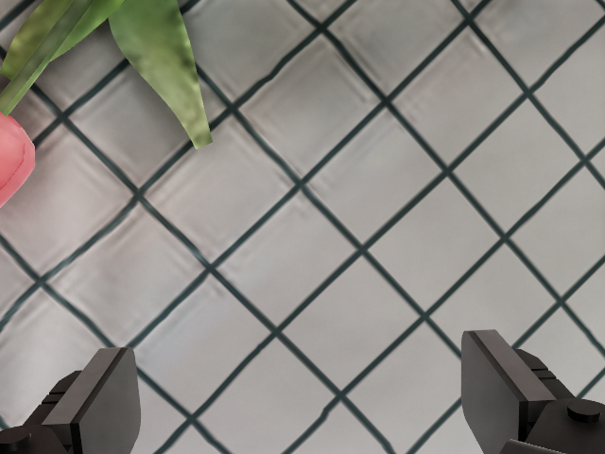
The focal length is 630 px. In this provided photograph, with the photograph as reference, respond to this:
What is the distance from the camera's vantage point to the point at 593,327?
269 mm

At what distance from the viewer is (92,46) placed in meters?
0.227

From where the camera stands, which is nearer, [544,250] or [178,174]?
[178,174]

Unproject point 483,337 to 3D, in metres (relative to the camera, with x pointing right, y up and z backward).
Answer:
(0.040, -0.024, -0.138)

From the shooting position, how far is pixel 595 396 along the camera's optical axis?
10.70 inches

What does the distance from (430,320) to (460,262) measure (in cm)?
2.7

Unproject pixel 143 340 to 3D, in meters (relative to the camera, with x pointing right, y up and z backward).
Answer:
(-0.061, -0.043, -0.239)

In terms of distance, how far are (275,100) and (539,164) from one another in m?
0.112

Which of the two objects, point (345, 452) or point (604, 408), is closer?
point (604, 408)

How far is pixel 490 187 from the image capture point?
0.840ft

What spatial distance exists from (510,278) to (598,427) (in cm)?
16.8

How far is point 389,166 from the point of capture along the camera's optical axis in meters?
0.249

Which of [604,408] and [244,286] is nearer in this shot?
[604,408]

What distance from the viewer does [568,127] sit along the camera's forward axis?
0.259m

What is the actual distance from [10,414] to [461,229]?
188 mm

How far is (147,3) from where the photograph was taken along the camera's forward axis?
0.744 feet

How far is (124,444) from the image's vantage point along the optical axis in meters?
0.134
